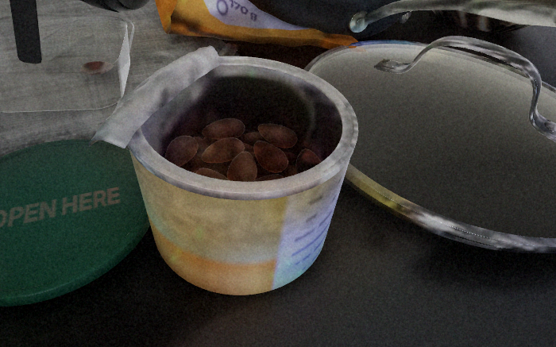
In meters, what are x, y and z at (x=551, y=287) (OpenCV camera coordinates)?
(0.122, 0.050, 0.150)

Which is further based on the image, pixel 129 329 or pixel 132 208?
pixel 132 208

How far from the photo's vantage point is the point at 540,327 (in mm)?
136

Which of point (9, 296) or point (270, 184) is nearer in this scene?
point (270, 184)

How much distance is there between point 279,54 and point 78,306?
9.33 inches

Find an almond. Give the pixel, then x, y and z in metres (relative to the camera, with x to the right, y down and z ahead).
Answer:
(278, 138), at (0.000, -0.016, 0.155)

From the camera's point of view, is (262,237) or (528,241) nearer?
(262,237)

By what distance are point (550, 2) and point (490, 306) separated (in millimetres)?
174

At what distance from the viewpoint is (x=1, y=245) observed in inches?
5.25

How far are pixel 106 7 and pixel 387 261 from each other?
0.16 metres

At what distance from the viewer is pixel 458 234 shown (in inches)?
5.93

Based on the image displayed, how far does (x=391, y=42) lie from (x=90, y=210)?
0.863 ft

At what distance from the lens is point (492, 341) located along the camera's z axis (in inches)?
5.13

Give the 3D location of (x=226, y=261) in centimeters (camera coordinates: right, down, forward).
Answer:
(-1.8, 3.0, 11.7)

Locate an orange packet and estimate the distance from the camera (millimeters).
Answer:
[204, 17], 266 millimeters

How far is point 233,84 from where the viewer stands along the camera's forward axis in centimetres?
15.7

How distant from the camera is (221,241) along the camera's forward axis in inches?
4.30

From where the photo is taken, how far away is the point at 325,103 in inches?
5.66

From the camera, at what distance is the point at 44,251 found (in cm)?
13.3
